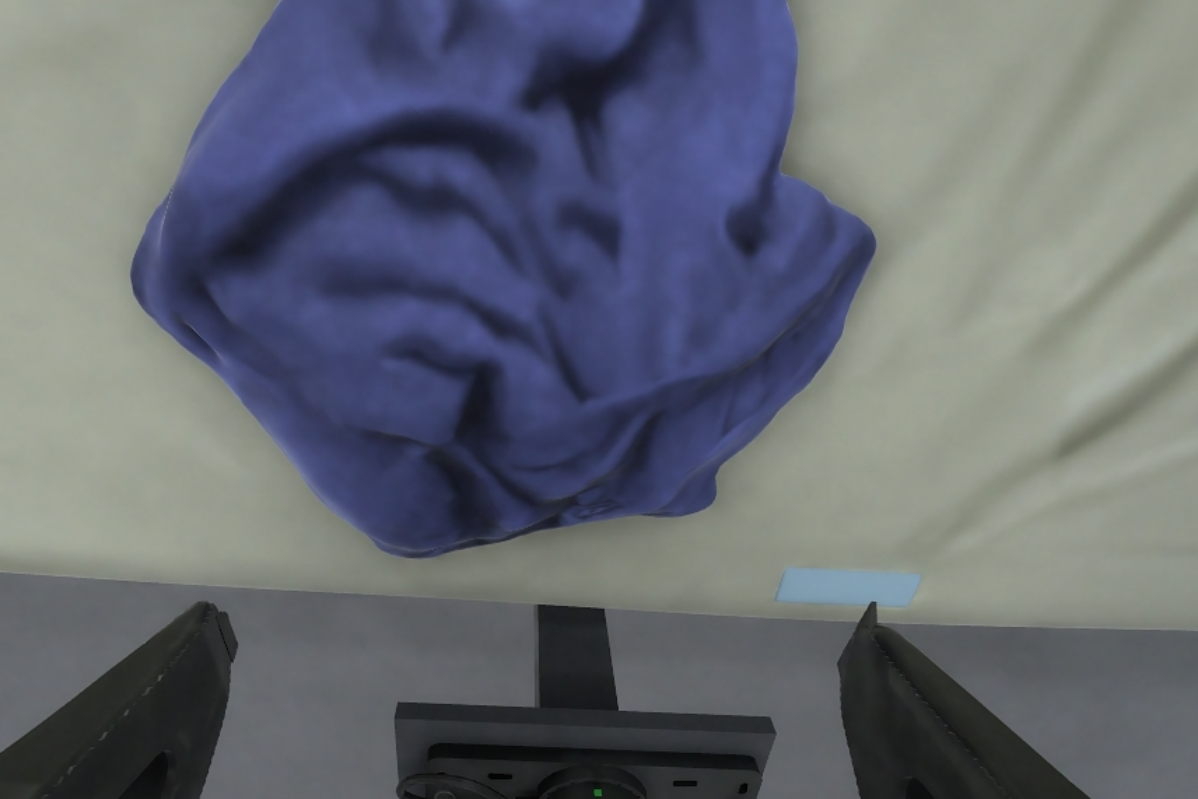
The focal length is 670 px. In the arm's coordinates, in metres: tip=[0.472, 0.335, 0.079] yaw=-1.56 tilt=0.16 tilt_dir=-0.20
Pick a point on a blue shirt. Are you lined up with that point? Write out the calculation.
Blue shirt: pixel (489, 351)
Going straight down, the gripper lands at: (531, 343)
Gap right in the image ≈ -0.013 m
Gap up in the image ≈ 0.000 m
Image right, in the arm's axes = (cos(yaw), sin(yaw)) = (cos(-1.56), sin(-1.56)) = (0.011, -1.000)
Image up, in the arm's axes = (-sin(yaw), cos(yaw)) = (1.000, 0.011)
Move = gap right × image right + gap up × image up = -0.013 × (0.011, -1.000) + 0.000 × (1.000, 0.011) = (0.000, 0.013) m
Goal = tip + move = (0.472, 0.335) + (0.000, 0.013) = (0.472, 0.348) m
Length of the move = √(0.000² + 0.013²) = 0.013 m
Lined up (within 0.02 m)? 0.013 < 0.02, so yes
